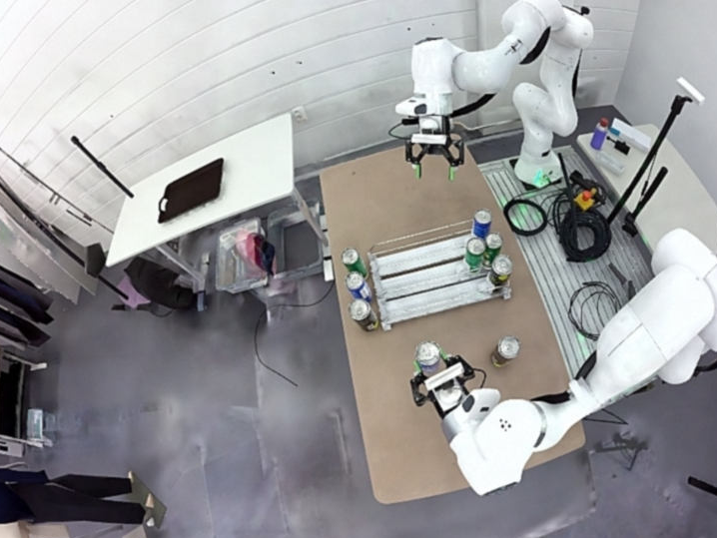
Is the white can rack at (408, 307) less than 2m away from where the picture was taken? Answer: yep
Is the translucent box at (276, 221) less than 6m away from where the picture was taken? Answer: yep
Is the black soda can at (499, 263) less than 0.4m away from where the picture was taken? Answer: nope
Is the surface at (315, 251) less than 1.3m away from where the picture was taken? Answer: nope
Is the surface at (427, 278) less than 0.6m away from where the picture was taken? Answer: nope
